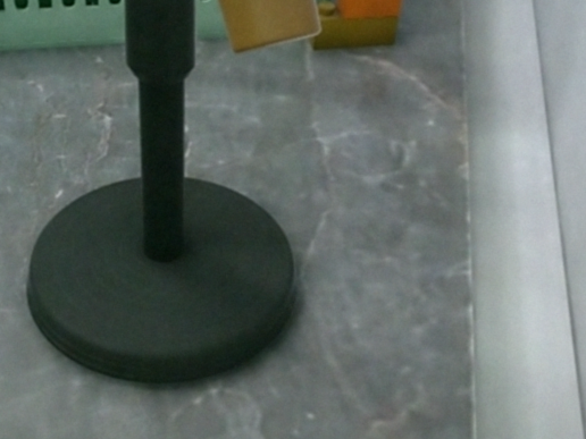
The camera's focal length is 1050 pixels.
Quick one: how much further out is the point at (535,109) than the black microphone stand located at (228,263)? In m, please. A rough figure will do.
Answer:
0.14
Let me know the depth of the point at (112,247). In m, please. A rough figure will do.
Answer:
0.43
Could you check if the point at (515,412) is closer to the camera than 0.32 m?
Answer:
No
For this image, is the point at (377,20) less than 0.2 m away from the camera?
Answer:
No
Next, the distance between the point at (535,109) and the black microphone stand located at (228,263). In m, please. A rough figure will do.
Answer:
0.22
distance from camera to the point at (306,192)? In m, please. A rough figure will do.
Answer:
0.49
